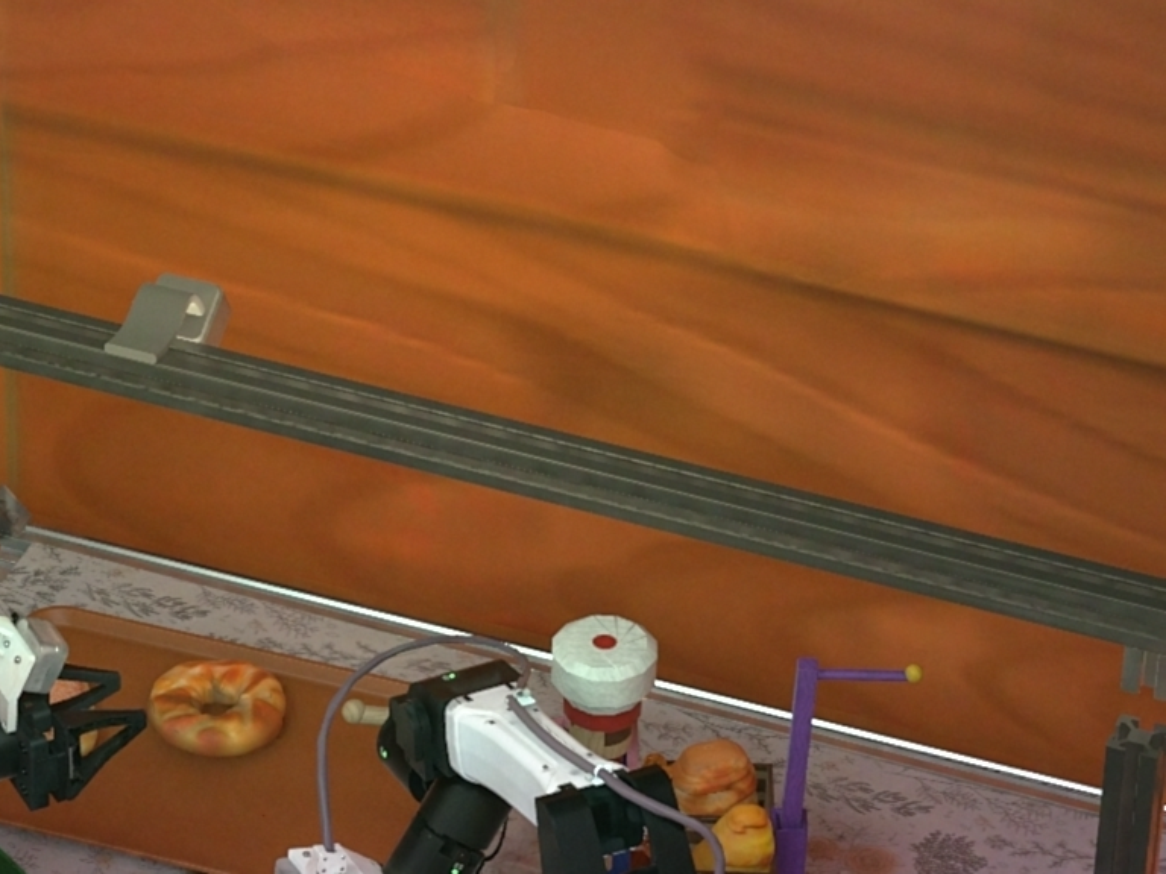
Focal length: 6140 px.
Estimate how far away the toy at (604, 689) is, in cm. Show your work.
Real span: about 8.4 cm
Edge pixels: (604, 616), (604, 732)
Span in the image = 732 - 616 = 116 px
Distance = focal length * real span / span in the image = 6140 * 8.4 / 116 = 444.6 cm
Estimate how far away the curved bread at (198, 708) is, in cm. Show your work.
Real span: about 10.7 cm
Edge pixels: (147, 708), (285, 708)
Span in the image = 285 - 147 = 138 px
Distance = focal length * real span / span in the image = 6140 * 10.7 / 138 = 476.1 cm
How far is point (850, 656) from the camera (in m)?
4.808
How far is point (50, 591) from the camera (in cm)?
494.4
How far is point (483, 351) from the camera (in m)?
4.781
